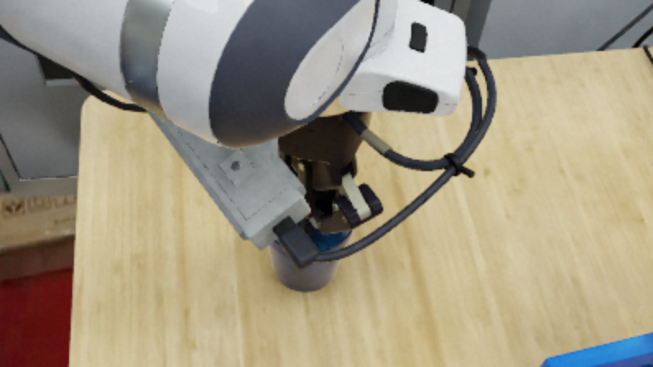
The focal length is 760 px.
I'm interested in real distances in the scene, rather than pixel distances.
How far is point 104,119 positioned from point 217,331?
26.1 cm

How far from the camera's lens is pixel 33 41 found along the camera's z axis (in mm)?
337

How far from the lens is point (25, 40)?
342 mm

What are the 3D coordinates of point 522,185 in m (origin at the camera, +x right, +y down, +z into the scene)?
(0.184, 0.002, 0.731)

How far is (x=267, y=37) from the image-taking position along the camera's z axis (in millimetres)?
290

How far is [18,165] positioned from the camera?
1.549 m

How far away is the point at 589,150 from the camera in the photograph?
0.761 metres

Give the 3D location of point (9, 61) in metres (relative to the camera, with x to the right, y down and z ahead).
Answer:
(-0.559, -0.215, 1.319)

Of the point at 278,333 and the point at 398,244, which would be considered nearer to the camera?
the point at 278,333

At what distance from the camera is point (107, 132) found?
0.741m

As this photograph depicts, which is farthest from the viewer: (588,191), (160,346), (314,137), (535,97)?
(535,97)

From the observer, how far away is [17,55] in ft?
4.294

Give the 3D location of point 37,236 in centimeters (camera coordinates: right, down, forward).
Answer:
(-61.6, 11.2, 158.5)

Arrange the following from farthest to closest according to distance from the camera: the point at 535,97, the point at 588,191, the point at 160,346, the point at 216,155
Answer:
1. the point at 535,97
2. the point at 588,191
3. the point at 160,346
4. the point at 216,155

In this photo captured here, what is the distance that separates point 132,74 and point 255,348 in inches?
14.02

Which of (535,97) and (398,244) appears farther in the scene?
(535,97)

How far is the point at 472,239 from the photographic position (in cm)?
69.3

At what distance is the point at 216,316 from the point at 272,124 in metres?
0.350

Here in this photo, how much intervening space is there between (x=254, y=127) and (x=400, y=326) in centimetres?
36.4

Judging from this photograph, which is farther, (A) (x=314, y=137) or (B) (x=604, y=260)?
(B) (x=604, y=260)

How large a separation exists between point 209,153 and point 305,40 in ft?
0.451

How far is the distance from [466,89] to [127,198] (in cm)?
36.1

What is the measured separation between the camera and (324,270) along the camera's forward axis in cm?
61.6
